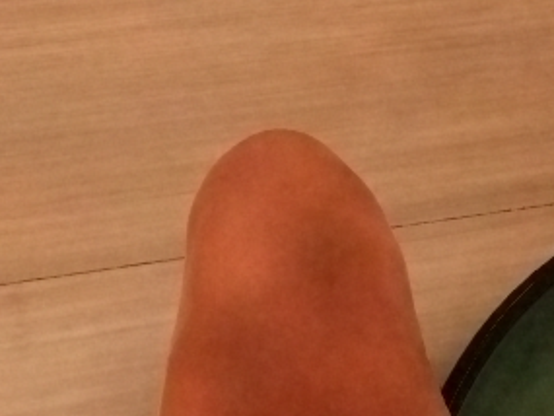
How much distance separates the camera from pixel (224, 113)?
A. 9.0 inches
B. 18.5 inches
A

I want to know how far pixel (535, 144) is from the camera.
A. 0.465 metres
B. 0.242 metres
B

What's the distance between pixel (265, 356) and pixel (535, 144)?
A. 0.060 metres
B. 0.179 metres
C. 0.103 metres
B

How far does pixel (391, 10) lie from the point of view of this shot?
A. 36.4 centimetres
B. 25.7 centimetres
B

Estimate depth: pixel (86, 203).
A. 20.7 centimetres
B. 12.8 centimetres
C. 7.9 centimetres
A

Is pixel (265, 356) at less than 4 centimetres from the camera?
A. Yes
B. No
B

